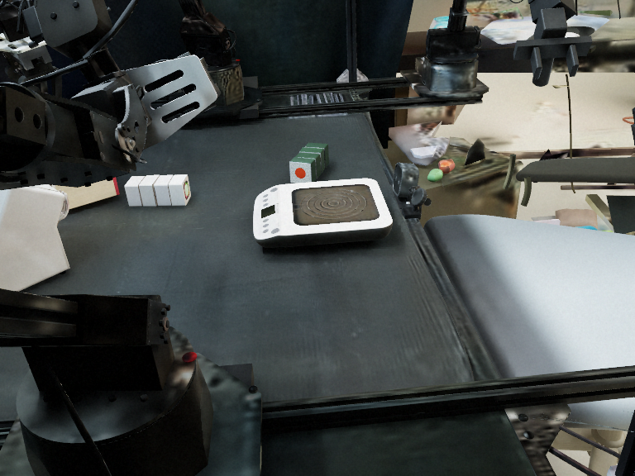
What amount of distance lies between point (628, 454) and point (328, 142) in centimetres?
85.7

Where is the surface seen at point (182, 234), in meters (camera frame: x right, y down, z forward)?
(-0.190, -0.005, 0.813)

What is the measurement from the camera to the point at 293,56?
1410mm

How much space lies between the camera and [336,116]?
123.3 centimetres

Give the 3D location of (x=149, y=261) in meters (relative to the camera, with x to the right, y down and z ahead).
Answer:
(-0.219, 0.031, 0.754)

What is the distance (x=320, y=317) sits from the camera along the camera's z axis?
0.634 meters

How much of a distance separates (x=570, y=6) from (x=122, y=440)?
2.618 feet

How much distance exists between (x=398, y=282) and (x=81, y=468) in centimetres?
41.0

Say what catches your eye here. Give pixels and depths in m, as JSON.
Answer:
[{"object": "white sushi slice", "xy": [159, 192], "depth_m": 0.880}, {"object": "white block", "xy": [180, 188], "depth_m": 0.875}, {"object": "white toy induction cooker", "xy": [301, 211], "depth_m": 0.783}, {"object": "streaky brown-green slab", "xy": [483, 168], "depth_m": 1.394}]

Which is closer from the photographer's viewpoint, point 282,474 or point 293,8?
point 282,474

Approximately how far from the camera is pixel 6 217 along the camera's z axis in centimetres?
65.9

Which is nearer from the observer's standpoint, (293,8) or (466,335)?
(466,335)

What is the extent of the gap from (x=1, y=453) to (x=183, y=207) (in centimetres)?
48.6

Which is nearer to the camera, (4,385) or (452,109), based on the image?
(4,385)

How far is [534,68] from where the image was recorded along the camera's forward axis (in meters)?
0.803

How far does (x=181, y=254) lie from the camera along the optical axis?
766 mm

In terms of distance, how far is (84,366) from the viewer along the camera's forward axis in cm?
39.1

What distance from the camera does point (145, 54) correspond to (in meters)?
1.373
